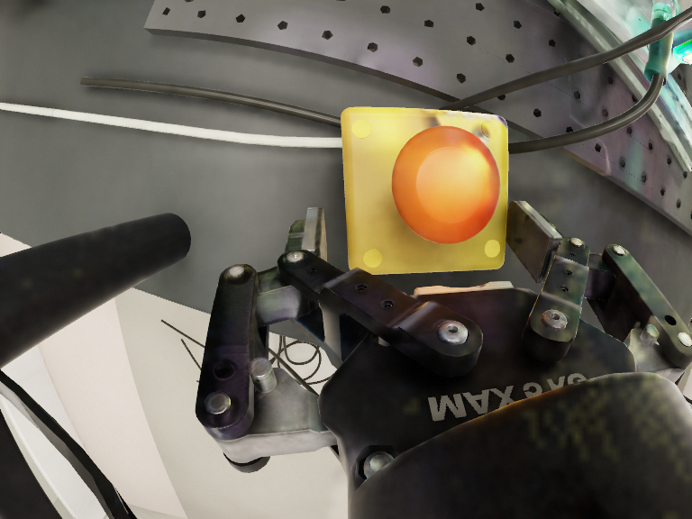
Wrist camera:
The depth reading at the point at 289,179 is 7.5 in.
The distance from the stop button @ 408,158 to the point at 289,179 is 4.0 in.
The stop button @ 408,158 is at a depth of 4.1 in.
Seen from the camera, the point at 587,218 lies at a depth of 7.7 in.
